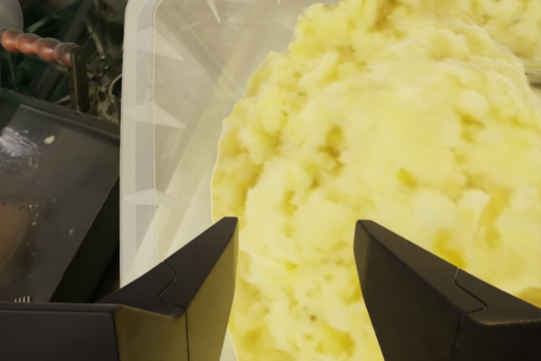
Work out how far the metal utensil is from the camera's viewpoint. Answer in cm. -> 19.3
To get my fingers lined up with the metal utensil, which way and how far do I move sideways, in cm? Positive means right. -> 12.4
How far up or down in the gripper frame must the TCP shift to be aligned with the spot at x=255, y=79, in cm? Count up as positive. -> 2.0
How far left or right of the fingertips is the spot at x=255, y=79, in cm? Positive means right. -> -1.7
